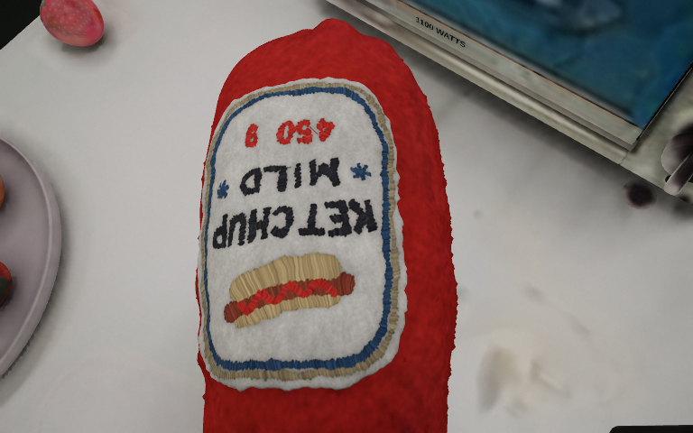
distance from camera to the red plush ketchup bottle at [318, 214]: 12cm
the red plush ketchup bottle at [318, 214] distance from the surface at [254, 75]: 5cm
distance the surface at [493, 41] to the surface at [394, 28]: 10cm
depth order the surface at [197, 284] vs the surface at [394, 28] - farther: the surface at [394, 28]
